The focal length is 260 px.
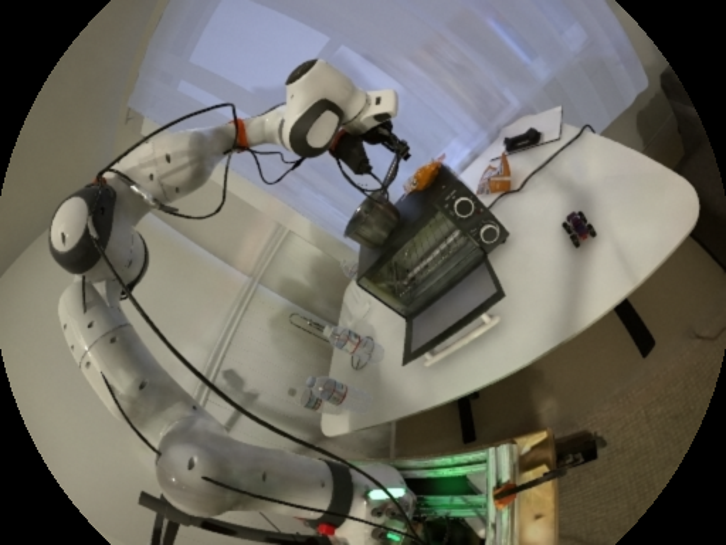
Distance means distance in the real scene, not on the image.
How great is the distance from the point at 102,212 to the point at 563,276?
709 mm

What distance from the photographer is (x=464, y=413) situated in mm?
1090

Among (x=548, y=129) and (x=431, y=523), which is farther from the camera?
(x=548, y=129)

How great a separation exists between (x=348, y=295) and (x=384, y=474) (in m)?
0.945

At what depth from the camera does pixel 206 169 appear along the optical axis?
31.7 cm

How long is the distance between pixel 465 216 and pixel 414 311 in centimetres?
29.6

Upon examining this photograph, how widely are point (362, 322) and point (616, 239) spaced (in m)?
0.855

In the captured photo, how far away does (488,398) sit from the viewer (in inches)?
41.67

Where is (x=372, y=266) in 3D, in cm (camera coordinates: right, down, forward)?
(2.3, -1.6, 63.3)

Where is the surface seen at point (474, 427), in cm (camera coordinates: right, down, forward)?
(54.4, 75.8, 100.6)

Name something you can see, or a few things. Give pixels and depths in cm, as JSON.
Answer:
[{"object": "silver saucepan", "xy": [367, 219], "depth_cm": 58.2}, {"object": "orange snack bag", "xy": [431, 169], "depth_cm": 52.7}, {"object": "white board", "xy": [549, 134], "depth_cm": 54.4}, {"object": "toy truck", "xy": [583, 229], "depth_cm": 32.8}]

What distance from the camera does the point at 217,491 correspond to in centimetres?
15.5

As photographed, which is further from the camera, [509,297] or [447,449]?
[447,449]

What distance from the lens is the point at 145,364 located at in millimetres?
225

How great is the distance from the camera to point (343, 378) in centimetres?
85.3

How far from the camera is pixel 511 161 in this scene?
0.673m

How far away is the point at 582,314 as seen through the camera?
0.307m

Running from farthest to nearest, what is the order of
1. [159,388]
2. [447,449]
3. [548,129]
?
[447,449]
[548,129]
[159,388]
